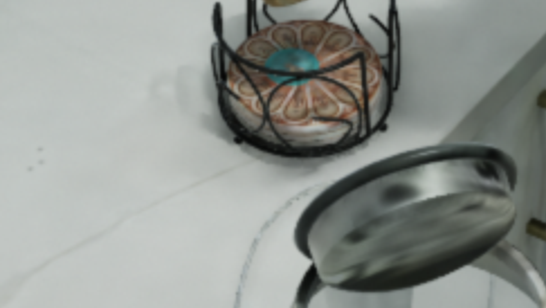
depth to the black wire coaster holder near <219, 30>:
4.2 feet
distance between the spot at pixel <540, 297> and the black wire coaster holder near <219, 30>:
1.4 feet
the spot at pixel <140, 295> z distance from camera:
4.1 feet
the spot at pixel <66, 187> vs the spot at pixel <540, 149> nearer:
The spot at pixel <66, 187>
the spot at pixel <540, 297> depth estimate:
3.0 feet
deeper of the spot at pixel <544, 183> and the spot at pixel <95, 160>:
The spot at pixel <544, 183>
the spot at pixel <374, 133> depth from viewpoint:
4.3 feet
